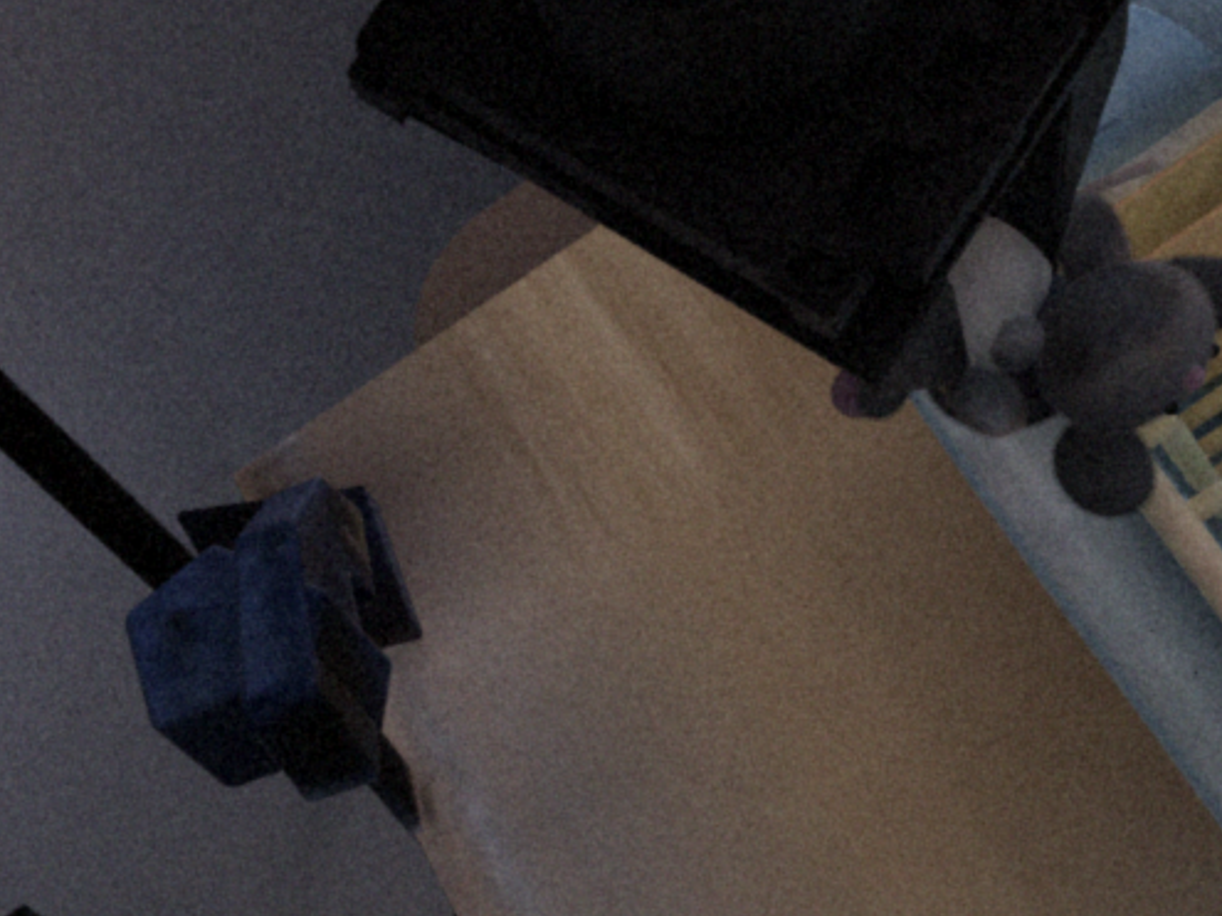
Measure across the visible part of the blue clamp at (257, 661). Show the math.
True size ≈ 6.1 cm
Edge pixels: (136, 663), (389, 660)
Size in the image = √((389 − 136)² + (663 − 660)²) = 253 px
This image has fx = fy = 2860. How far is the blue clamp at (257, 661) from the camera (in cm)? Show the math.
Depth = focal length × true size ÷ size in the image = 2860 × 6.1 ÷ 253 = 69.0 cm
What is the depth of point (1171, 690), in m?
0.571
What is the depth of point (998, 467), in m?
0.610
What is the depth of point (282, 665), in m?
0.671
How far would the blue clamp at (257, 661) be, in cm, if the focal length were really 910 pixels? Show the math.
Depth = focal length × true size ÷ size in the image = 910 × 6.1 ÷ 253 = 21.9 cm
